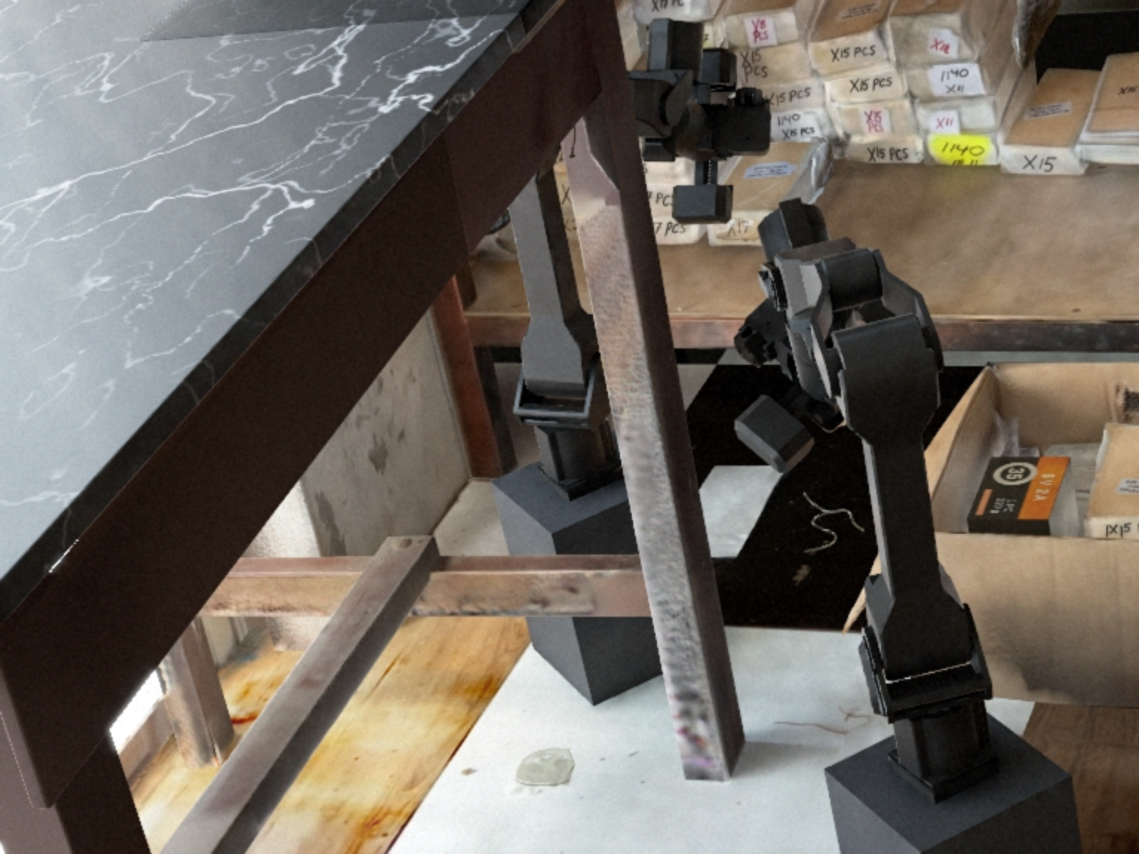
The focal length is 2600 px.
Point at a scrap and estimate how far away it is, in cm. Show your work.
Position in the image: (559, 770)
Edge pixels: (519, 766), (573, 766)
Size in pixels = 573 - 519 = 54 px
Real size: about 5.5 cm
Depth = focal length * real size / size in pixels = 2600 * 5.5 / 54 = 264.8 cm
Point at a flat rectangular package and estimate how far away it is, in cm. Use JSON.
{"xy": [1034, 140], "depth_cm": 294.3}
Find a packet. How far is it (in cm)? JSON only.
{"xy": [926, 82], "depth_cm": 298.0}
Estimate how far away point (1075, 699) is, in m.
2.360
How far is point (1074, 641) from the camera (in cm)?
235.1
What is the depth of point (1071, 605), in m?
2.344
